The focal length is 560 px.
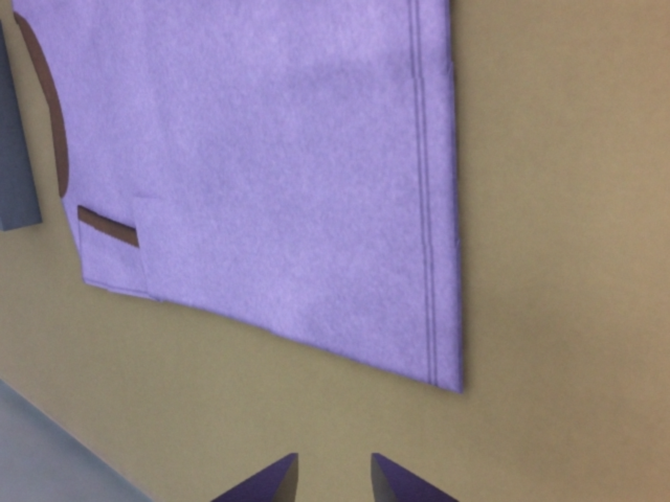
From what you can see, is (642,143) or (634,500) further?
(634,500)

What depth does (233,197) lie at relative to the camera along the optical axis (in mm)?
370

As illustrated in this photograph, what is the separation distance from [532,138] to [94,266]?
1.381 ft

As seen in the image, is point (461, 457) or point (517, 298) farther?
point (461, 457)

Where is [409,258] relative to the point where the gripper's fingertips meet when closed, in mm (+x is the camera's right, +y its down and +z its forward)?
(39, -75, 86)

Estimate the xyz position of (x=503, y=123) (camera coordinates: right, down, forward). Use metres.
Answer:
(0.074, -0.056, 0.246)

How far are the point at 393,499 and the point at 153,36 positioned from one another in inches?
13.37

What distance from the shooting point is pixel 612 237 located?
230 millimetres

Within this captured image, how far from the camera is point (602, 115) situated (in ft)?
0.72

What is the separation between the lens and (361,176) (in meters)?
0.30

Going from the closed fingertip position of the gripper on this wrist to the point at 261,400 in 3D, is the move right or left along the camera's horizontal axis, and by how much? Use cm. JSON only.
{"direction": "left", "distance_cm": 5.6}

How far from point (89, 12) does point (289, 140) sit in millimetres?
216

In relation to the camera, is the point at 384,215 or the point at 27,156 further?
the point at 27,156

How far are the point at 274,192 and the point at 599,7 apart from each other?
19.9 centimetres

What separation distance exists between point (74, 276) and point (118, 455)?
0.696 feet

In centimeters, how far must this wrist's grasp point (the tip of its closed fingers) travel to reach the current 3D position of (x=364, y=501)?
19.3

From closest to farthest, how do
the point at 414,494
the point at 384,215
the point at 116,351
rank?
the point at 414,494, the point at 384,215, the point at 116,351

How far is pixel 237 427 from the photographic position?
17.86 inches

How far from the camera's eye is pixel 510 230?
0.26 metres

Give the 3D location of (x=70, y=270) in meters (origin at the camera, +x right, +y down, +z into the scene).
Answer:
(-0.273, 0.020, 0.578)

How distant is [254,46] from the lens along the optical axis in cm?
32.2

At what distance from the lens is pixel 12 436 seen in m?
0.76

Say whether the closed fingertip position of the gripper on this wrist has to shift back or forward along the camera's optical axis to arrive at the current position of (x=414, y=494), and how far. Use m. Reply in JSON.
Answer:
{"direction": "back", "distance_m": 0.051}

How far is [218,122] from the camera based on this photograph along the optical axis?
36.0 centimetres

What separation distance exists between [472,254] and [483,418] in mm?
91

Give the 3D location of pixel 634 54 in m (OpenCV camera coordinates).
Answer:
(0.111, -0.073, 0.207)

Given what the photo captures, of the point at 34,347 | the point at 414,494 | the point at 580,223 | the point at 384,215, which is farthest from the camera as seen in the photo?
the point at 34,347
